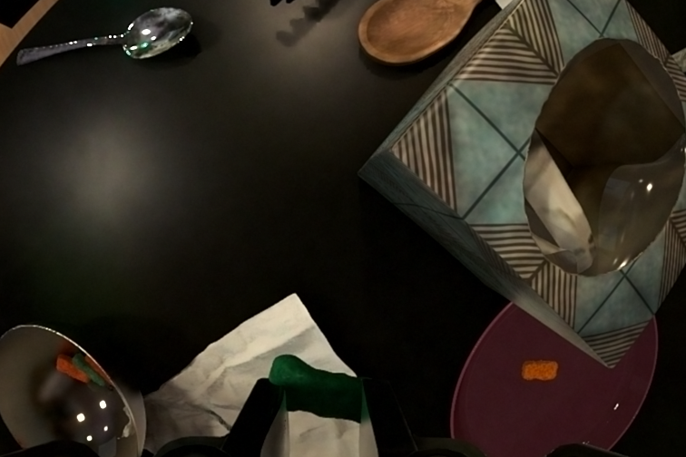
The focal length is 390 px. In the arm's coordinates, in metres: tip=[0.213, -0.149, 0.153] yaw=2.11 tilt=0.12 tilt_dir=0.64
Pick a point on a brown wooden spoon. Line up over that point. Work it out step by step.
Brown wooden spoon: pixel (398, 39)
Going straight down, the gripper lands at: (323, 281)
Offset right in the image ≈ 0.044 m
Offset up in the image ≈ 0.150 m
Image right, in the arm's axes = (cos(yaw), sin(yaw)) = (cos(2.11), sin(2.11)) = (-0.513, 0.858)
Image up, in the arm's axes = (-sin(yaw), cos(yaw)) = (-0.858, -0.513)
Move = offset right × image right + offset up × image up = 0.044 × (-0.513, 0.858) + 0.150 × (-0.858, -0.513) = (-0.151, -0.039) m
Target = tip + move = (0.213, -0.149) + (-0.151, -0.039) = (0.062, -0.188) m
Distance to move = √((-0.151)² + (-0.039)²) = 0.156 m
Lined up before the move (within 0.02 m)? 0.156 ≥ 0.02, so no
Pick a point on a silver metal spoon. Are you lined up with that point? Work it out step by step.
Silver metal spoon: pixel (141, 35)
Going straight down, the gripper lands at: (323, 281)
Offset right in the image ≈ -0.123 m
Offset up in the image ≈ 0.164 m
Image right, in the arm's axes = (cos(yaw), sin(yaw)) = (cos(2.11), sin(2.11)) = (-0.513, 0.858)
Image up, in the arm's axes = (-sin(yaw), cos(yaw)) = (-0.858, -0.513)
Move = offset right × image right + offset up × image up = -0.123 × (-0.513, 0.858) + 0.164 × (-0.858, -0.513) = (-0.078, -0.190) m
Target = tip + move = (0.213, -0.149) + (-0.078, -0.190) = (0.135, -0.339) m
Distance to move = √((-0.078)² + (-0.190)²) = 0.205 m
Lined up (within 0.02 m)? 0.205 ≥ 0.02, so no
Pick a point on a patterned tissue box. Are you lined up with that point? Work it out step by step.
Patterned tissue box: pixel (667, 182)
Going straight down, the gripper lands at: (323, 281)
Offset right in the image ≈ 0.121 m
Offset up in the image ≈ 0.063 m
Image right, in the arm's axes = (cos(yaw), sin(yaw)) = (cos(2.11), sin(2.11)) = (-0.513, 0.858)
Image up, in the arm's axes = (-sin(yaw), cos(yaw)) = (-0.858, -0.513)
Move = offset right × image right + offset up × image up = 0.121 × (-0.513, 0.858) + 0.063 × (-0.858, -0.513) = (-0.116, 0.071) m
Target = tip + move = (0.213, -0.149) + (-0.116, 0.071) = (0.097, -0.078) m
Distance to move = √((-0.116)² + 0.071²) = 0.136 m
Lined up (within 0.02 m)? 0.136 ≥ 0.02, so no
